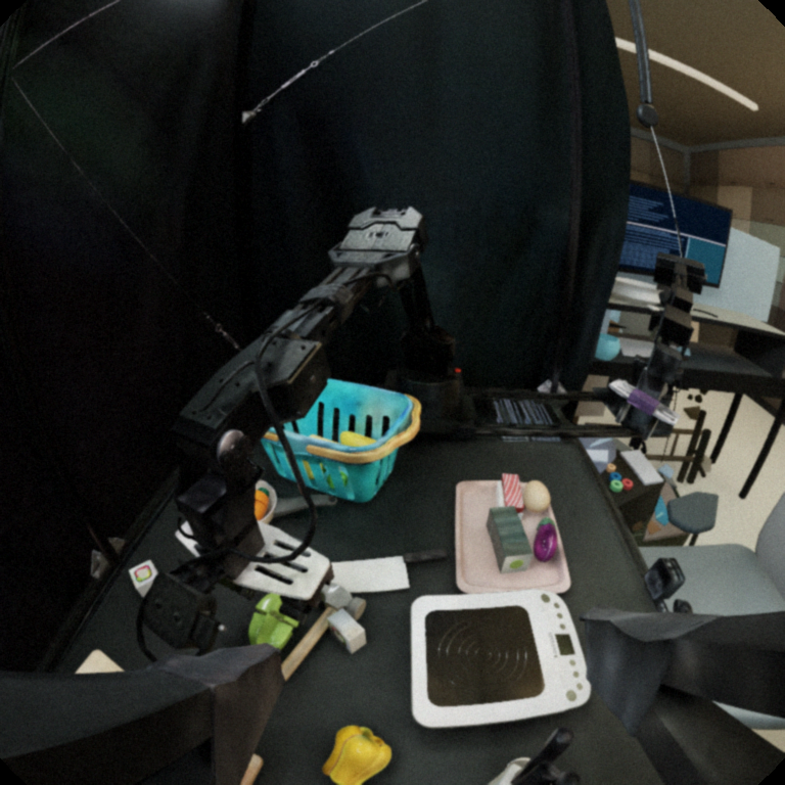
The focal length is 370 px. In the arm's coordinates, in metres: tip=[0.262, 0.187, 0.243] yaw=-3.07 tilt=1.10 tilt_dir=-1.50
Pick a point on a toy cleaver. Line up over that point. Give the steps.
Toy cleaver: at (368, 579)
Spot straight below the gripper: (399, 773)
Offset right in the picture ≈ -0.036 m
Offset up in the picture ≈ 0.240 m
Picture right, in the arm's axes = (cos(yaw), sin(yaw)) = (cos(-3.07), sin(-3.07)) = (-0.997, -0.072)
Picture up, in the arm's axes = (-sin(yaw), cos(yaw)) = (0.072, -0.997)
Move = offset right × picture right + offset up × picture up = -0.036 × (-0.997, -0.072) + 0.240 × (0.072, -0.997) = (0.053, -0.237) m
Target = tip + move = (0.262, 0.187) + (0.053, -0.237) = (0.315, -0.050) m
Length of the move = √(0.053² + (-0.237)²) = 0.243 m
Lined up before moving (within 0.02 m)? 0.243 ≥ 0.02, so no
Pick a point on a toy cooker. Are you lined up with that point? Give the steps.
Toy cooker: at (523, 677)
Spot straight below the gripper: (399, 773)
Offset right in the picture ≈ 0.120 m
Offset up in the picture ≈ 0.085 m
Picture right, in the arm's axes = (cos(yaw), sin(yaw)) = (cos(-3.07), sin(-3.07)) = (-0.997, -0.072)
Picture up, in the arm's axes = (-sin(yaw), cos(yaw)) = (0.072, -0.997)
Move = offset right × picture right + offset up × picture up = 0.120 × (-0.997, -0.072) + 0.085 × (0.072, -0.997) = (-0.114, -0.093) m
Target = tip + move = (0.262, 0.187) + (-0.114, -0.093) = (0.148, 0.094) m
Length of the move = √((-0.114)² + (-0.093)²) = 0.147 m
Lined up (within 0.02 m)? 0.147 ≥ 0.02, so no
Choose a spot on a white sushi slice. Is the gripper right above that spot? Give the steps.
White sushi slice: at (339, 627)
Spot straight below the gripper: (399, 773)
Offset right in the picture ≈ -0.060 m
Offset up in the picture ≈ 0.152 m
Picture right, in the arm's axes = (cos(yaw), sin(yaw)) = (cos(-3.07), sin(-3.07)) = (-0.997, -0.072)
Picture up, in the arm's axes = (-sin(yaw), cos(yaw)) = (0.072, -0.997)
Move = offset right × picture right + offset up × picture up = -0.060 × (-0.997, -0.072) + 0.152 × (0.072, -0.997) = (0.071, -0.147) m
Target = tip + move = (0.262, 0.187) + (0.071, -0.147) = (0.333, 0.040) m
Length of the move = √(0.071² + (-0.147)²) = 0.163 m
Lined up (within 0.02 m)? 0.163 ≥ 0.02, so no
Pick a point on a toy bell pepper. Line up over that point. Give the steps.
Toy bell pepper: at (349, 734)
Spot straight below the gripper: (399, 773)
Offset right in the picture ≈ -0.043 m
Offset up in the picture ≈ 0.032 m
Picture right, in the arm's axes = (cos(yaw), sin(yaw)) = (cos(-3.07), sin(-3.07)) = (-0.997, -0.072)
Picture up, in the arm's axes = (-sin(yaw), cos(yaw)) = (0.072, -0.997)
Move = offset right × picture right + offset up × picture up = -0.043 × (-0.997, -0.072) + 0.032 × (0.072, -0.997) = (0.045, -0.029) m
Target = tip + move = (0.262, 0.187) + (0.045, -0.029) = (0.307, 0.158) m
Length of the move = √(0.045² + (-0.029)²) = 0.054 m
Lined up before moving (within 0.02 m)? 0.054 ≥ 0.02, so no
